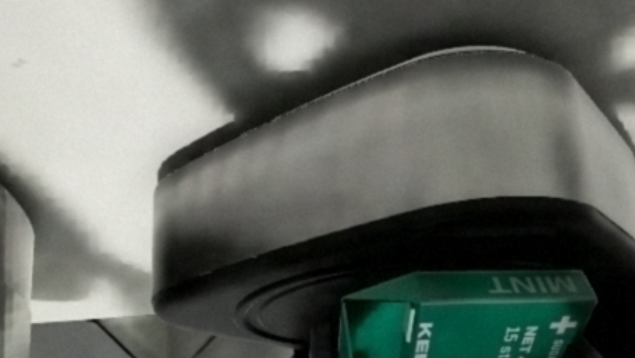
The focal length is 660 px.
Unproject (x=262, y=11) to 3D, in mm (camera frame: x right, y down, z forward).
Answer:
(-12, -36, 149)

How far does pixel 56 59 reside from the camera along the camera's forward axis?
0.161 m

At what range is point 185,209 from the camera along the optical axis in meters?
0.189

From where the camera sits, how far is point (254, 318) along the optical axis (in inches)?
8.12

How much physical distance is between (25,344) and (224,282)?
9.4 cm

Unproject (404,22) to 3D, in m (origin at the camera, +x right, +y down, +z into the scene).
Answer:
(0.020, -0.035, 0.154)

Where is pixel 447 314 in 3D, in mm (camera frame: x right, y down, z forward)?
(28, 29, 135)

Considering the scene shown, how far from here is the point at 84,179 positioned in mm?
219

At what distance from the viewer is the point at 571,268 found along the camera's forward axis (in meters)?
0.168

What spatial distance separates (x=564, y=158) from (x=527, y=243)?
22 mm

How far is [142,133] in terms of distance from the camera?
0.194 metres

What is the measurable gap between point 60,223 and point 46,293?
3.92 inches

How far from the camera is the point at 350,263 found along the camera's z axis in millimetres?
160

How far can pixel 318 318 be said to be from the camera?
20.8 cm

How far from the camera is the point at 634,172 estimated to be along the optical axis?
0.193m
